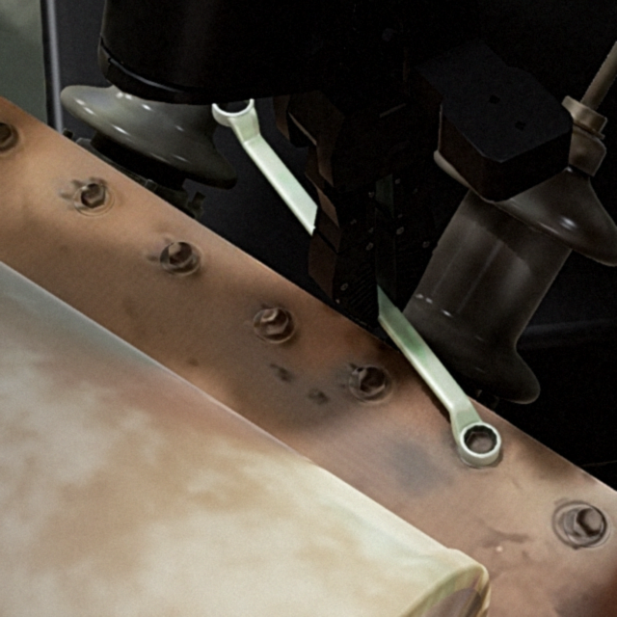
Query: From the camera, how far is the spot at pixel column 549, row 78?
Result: Around 1.57 m.
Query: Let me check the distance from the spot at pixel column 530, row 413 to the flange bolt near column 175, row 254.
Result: Around 0.59 m.
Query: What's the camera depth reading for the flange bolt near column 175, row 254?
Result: Around 0.98 m.
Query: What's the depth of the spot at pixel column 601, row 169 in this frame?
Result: Around 1.51 m.
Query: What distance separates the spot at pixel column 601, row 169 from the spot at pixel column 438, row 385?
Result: Around 0.64 m.
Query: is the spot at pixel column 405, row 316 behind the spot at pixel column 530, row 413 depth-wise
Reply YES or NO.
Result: NO.
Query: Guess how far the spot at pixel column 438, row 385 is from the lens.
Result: Around 0.92 m.
